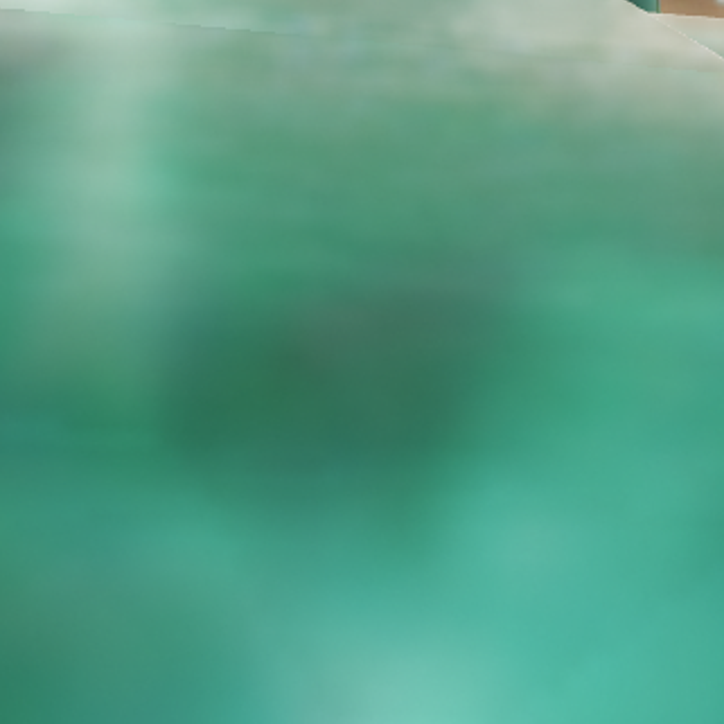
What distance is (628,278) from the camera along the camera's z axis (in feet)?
0.192

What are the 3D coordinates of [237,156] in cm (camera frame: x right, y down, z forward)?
(-0.5, -0.9, 6.0)

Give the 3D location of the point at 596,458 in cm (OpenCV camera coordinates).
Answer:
(0.9, 0.4, 5.5)

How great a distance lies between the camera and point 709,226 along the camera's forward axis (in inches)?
2.38

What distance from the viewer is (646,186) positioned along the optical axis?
0.202ft

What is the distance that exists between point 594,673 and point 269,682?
0.039 feet

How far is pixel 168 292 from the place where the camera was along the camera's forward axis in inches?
2.20

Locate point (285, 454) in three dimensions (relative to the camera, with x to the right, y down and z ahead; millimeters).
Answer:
(-3, 4, 54)

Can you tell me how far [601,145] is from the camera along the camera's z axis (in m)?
0.063

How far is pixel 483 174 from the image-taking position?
0.061 m

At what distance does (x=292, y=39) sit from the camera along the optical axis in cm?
7.0

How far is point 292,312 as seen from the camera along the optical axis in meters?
0.056

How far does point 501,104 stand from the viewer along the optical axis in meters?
0.065
